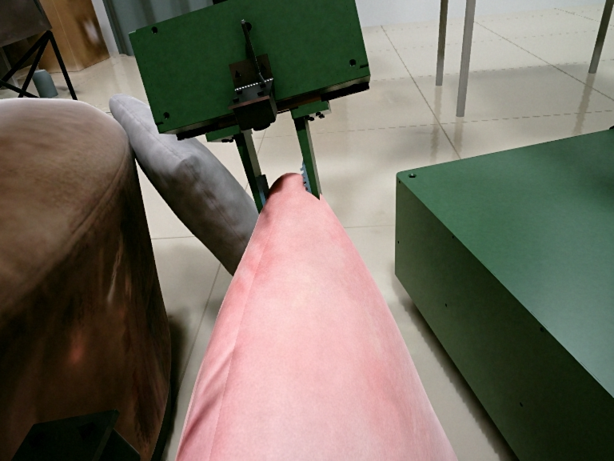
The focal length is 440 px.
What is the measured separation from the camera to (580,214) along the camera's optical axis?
1.716 feet

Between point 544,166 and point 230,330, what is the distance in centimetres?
57.7

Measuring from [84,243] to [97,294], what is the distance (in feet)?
0.17

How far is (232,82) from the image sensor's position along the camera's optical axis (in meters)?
0.30

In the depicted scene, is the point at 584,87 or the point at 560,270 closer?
the point at 560,270

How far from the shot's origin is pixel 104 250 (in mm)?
404

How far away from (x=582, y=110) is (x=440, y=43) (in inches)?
22.95

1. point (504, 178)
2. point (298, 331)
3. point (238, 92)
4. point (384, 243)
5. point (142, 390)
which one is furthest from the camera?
point (384, 243)

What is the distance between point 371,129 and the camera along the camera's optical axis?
1479 millimetres

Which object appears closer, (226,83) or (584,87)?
(226,83)

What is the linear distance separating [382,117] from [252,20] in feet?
4.39

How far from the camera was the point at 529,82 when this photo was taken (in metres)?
1.73

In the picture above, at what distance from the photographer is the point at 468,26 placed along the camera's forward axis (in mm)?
1338

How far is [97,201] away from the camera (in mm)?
403

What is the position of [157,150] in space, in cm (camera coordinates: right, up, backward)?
(-16.9, 9.0, -49.3)

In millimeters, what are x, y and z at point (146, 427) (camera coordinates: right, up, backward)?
(-186, -228, -507)

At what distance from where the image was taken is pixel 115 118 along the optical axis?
2.052 ft

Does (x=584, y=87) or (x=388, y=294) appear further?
(x=584, y=87)

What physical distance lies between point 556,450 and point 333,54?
40.2cm

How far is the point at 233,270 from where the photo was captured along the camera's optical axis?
0.61 m

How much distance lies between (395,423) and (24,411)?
0.26 m

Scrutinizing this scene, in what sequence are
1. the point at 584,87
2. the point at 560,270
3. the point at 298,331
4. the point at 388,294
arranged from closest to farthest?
the point at 298,331 → the point at 560,270 → the point at 388,294 → the point at 584,87

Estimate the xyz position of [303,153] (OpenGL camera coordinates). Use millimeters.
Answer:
(-3, 55, -312)
